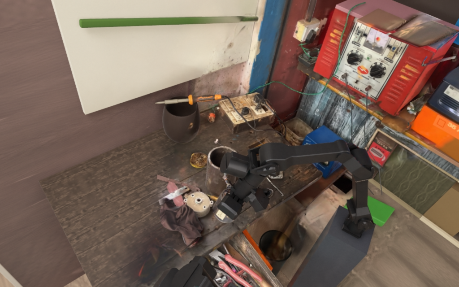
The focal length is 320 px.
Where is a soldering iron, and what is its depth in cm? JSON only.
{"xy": [194, 100], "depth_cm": 126.6}
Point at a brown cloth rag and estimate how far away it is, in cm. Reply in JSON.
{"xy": [176, 218], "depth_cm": 100.8}
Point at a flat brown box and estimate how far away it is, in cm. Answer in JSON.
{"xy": [375, 18], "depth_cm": 126.3}
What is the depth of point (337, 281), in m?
1.266
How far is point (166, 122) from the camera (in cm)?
125.2
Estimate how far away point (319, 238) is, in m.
1.323
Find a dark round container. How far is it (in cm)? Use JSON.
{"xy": [182, 129], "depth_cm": 124.9}
